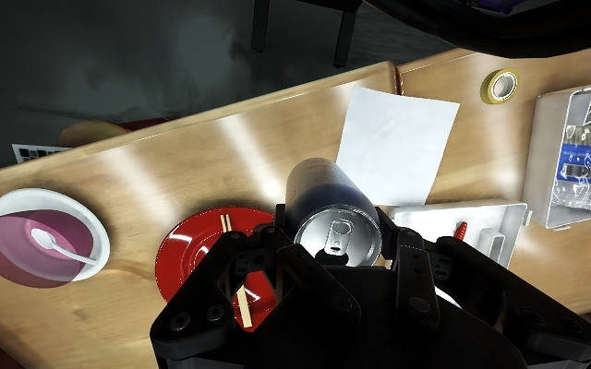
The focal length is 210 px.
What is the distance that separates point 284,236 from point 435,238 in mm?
367

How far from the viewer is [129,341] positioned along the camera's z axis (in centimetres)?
40.6

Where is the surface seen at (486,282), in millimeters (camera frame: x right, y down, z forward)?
(83, 43, 91)

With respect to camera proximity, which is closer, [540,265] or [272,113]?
[272,113]

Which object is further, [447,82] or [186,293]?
[447,82]

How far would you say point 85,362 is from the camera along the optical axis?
41.6 cm

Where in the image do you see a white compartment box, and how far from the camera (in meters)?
[564, 102], 0.273 meters

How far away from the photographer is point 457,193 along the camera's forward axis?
347mm

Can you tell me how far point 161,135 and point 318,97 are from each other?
223 mm

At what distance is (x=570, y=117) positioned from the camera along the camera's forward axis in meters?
0.290

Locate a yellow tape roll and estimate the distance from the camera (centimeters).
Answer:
[509,80], 28.7 centimeters

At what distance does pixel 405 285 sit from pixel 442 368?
0.91 inches

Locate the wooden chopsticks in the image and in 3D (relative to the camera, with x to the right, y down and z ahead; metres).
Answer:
(247, 318), at (-0.086, 0.240, 0.373)

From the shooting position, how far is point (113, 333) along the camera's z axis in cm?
39.7

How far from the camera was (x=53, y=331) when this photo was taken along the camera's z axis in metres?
0.386

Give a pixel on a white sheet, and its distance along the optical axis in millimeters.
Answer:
(379, 164), 318 millimeters

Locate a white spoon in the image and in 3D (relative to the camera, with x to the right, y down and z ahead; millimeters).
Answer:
(48, 241), at (-368, 85, 312)

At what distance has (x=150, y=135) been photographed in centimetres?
28.8

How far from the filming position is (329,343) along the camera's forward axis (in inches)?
2.43

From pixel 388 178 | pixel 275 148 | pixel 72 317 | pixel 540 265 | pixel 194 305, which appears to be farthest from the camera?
pixel 540 265

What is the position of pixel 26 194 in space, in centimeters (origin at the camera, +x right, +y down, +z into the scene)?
(-36.4, 1.3, 28.2)

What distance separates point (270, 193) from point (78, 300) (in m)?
0.394
